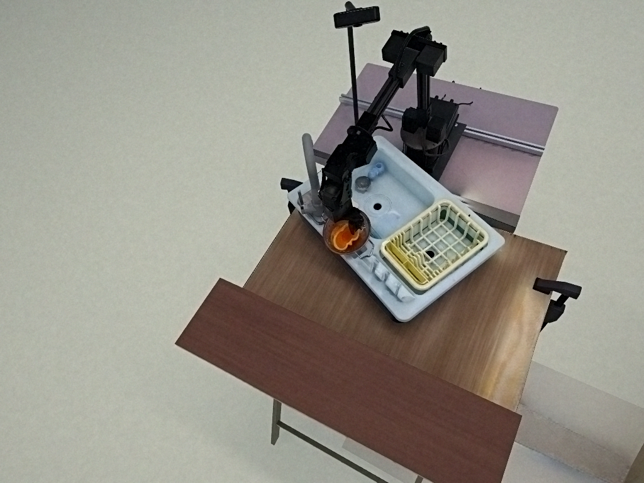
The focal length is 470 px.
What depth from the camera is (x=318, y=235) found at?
1.022 metres

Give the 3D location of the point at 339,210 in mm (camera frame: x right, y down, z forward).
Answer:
(31, -56, 838)

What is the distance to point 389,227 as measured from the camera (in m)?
1.029

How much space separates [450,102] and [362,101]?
0.837 ft

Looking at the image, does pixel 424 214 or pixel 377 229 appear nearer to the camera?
pixel 424 214

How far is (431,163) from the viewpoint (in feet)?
3.721

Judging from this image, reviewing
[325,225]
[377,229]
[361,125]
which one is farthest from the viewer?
[377,229]

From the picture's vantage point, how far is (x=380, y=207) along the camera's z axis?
1.085m

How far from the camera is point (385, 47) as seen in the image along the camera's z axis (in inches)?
32.56

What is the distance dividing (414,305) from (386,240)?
145 mm

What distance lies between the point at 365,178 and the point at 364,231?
197mm

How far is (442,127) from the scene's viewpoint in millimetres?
1032

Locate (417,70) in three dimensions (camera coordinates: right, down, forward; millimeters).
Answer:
(168, -302, 823)

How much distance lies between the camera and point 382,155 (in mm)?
1080

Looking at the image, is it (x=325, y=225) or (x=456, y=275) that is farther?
(x=325, y=225)

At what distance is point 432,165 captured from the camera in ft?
3.733

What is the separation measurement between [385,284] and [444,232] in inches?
7.93
